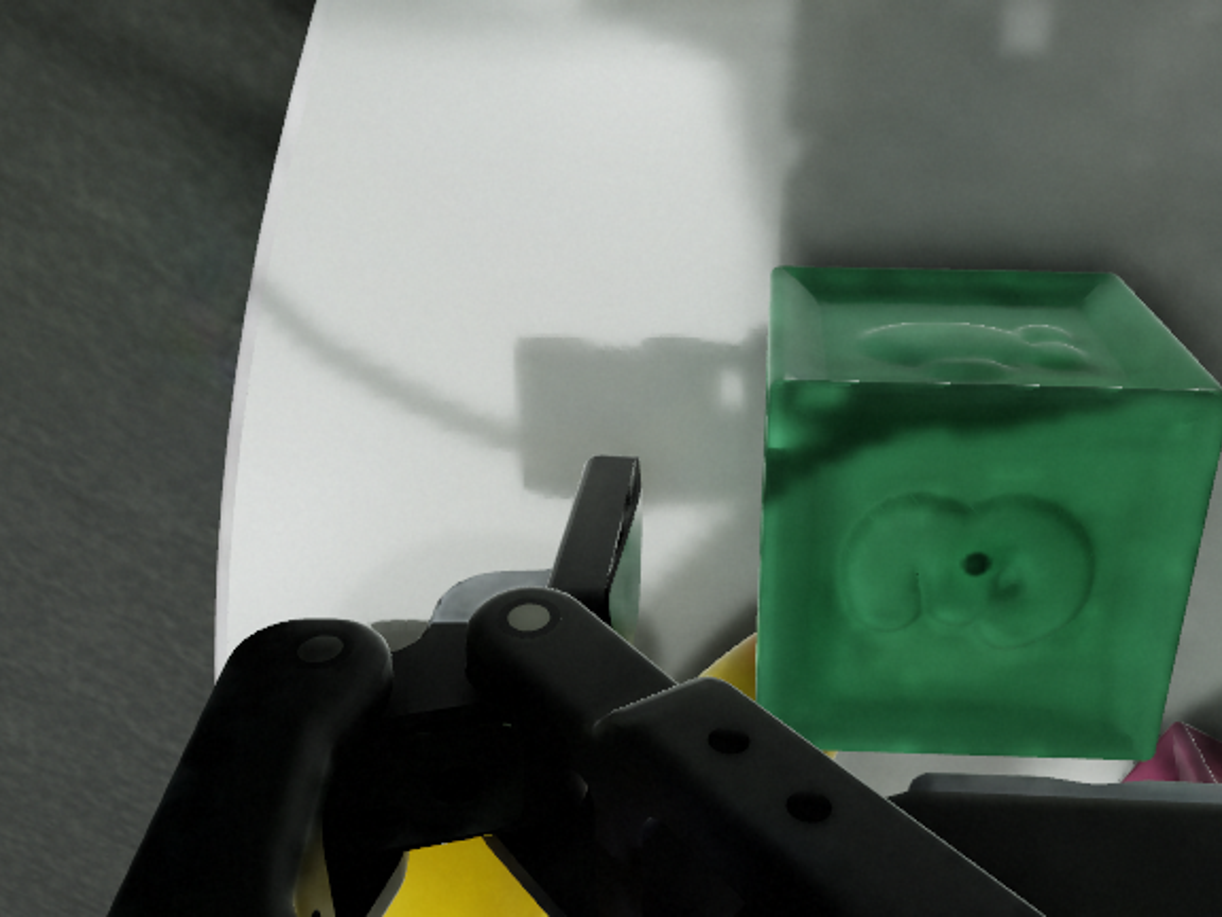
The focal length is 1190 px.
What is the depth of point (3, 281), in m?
0.985
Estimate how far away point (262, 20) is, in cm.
88.6
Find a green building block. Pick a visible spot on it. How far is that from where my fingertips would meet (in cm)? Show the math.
Where the fingertips would meet: at (948, 484), depth: about 17.0 cm
Green building block: at (917, 514), depth: about 15.0 cm
Forward = object depth - fingertip depth = 15.0 - 17.0 = -2.0 cm
Right of the fingertips: about -0.8 cm
Down from the fingertips: about 0.3 cm
Straight-line distance = sqrt(forward^2 + right^2 + down^2) = sqrt((-2.0)^2 + (-0.8)^2 + 0.3^2) = 2.2 cm
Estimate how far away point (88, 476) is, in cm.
106.1
